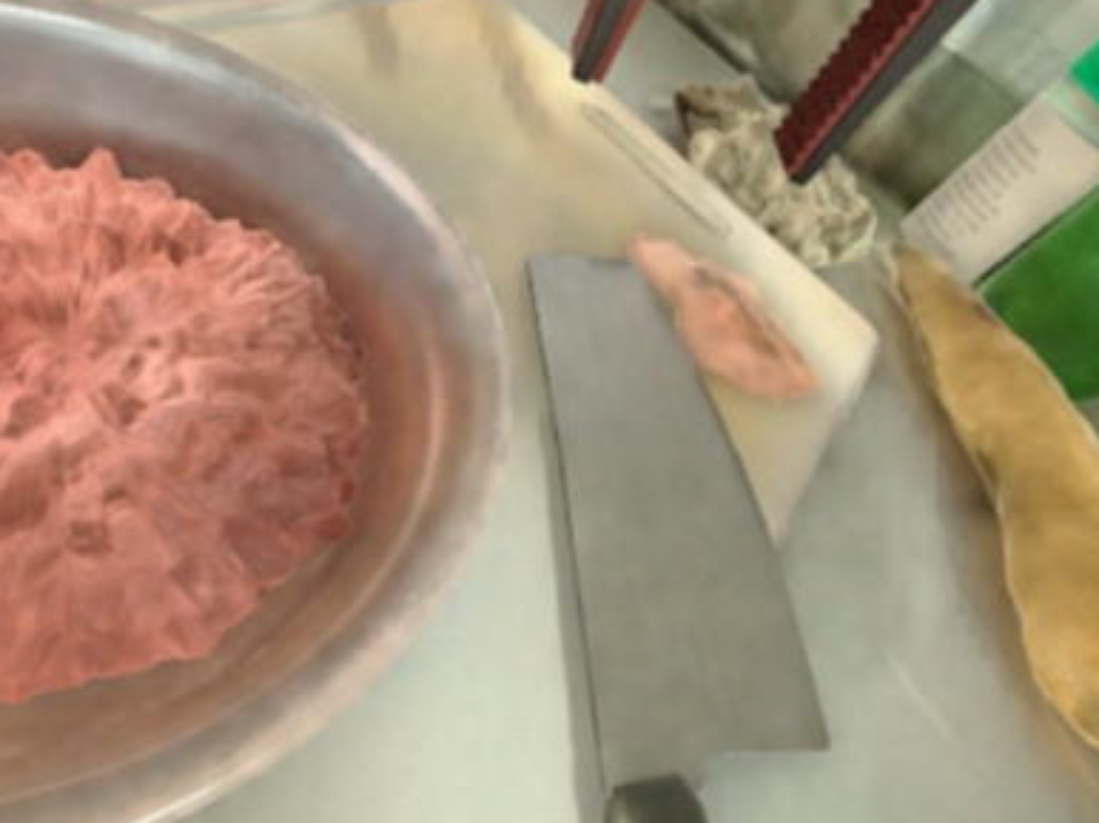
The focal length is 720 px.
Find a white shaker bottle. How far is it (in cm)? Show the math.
Position in the image: (1077, 138)
Opposite edges: (984, 145), (1050, 221)
Size in the image = √((1050 - 984)² + (221 - 145)²) = 101 px
True size ≈ 5.9 cm
Depth = focal length × true size / size in the image = 720 × 5.9 / 101 = 42.1 cm
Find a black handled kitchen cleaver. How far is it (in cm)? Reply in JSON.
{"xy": [664, 625], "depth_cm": 20.5}
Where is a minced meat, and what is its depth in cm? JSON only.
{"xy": [177, 411], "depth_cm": 14.3}
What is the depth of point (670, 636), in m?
0.203
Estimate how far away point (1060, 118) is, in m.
0.392
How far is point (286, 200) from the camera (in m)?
0.200
